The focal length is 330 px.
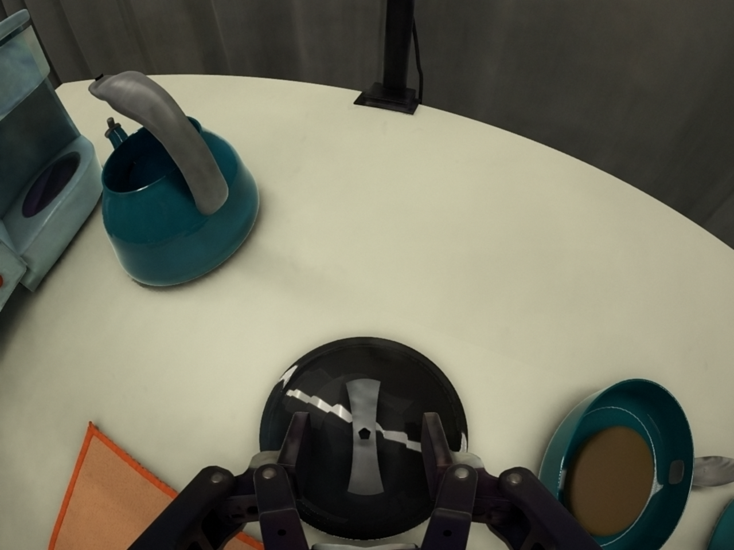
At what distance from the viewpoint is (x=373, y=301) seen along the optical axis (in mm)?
202

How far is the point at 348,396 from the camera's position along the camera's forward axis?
0.16 metres

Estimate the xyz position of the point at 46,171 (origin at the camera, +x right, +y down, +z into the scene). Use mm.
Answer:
(-339, -110, 223)

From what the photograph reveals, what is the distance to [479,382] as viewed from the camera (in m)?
0.17

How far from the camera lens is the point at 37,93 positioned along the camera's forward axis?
0.18 meters

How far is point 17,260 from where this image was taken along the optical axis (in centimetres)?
16.7

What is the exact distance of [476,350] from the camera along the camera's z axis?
0.18 meters

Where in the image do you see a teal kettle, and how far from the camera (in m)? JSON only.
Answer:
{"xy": [191, 201], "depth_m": 0.175}

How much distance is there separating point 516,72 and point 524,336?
322mm

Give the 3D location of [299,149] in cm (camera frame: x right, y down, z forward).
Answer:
(-6.0, -11.0, 27.5)

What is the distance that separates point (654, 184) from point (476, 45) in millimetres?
315

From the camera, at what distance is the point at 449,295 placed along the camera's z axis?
0.666ft

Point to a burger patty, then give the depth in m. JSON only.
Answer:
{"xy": [608, 479], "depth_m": 0.127}

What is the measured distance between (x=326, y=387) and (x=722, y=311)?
0.37 meters

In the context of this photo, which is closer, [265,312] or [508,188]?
[265,312]

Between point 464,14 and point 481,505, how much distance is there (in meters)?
0.44

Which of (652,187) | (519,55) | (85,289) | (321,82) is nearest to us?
(85,289)

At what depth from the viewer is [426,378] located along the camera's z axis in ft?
0.56

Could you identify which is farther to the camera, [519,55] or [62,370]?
[519,55]
